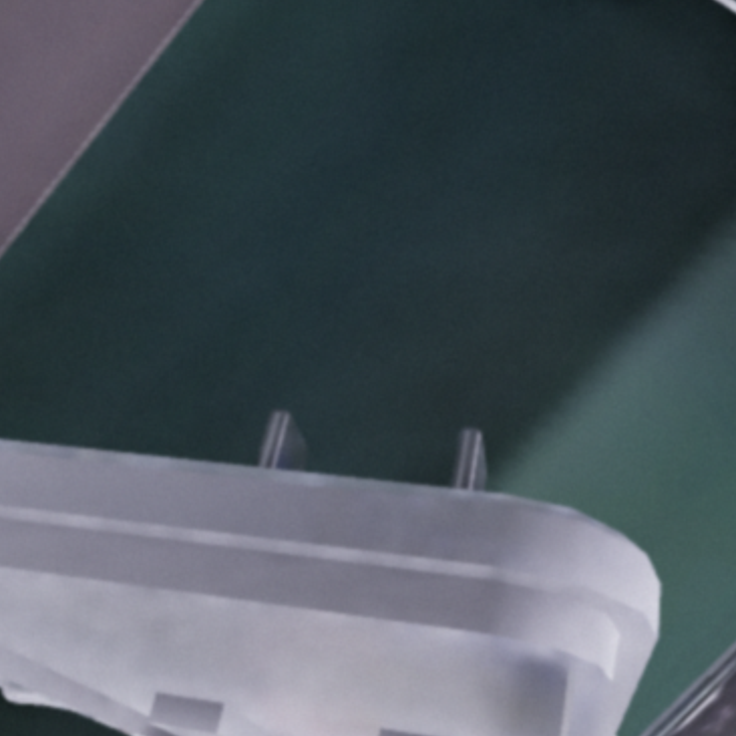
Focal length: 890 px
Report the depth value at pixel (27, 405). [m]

around 0.33 meters

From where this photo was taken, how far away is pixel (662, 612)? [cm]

around 43 centimeters

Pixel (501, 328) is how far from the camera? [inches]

around 14 inches

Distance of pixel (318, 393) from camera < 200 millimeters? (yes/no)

no

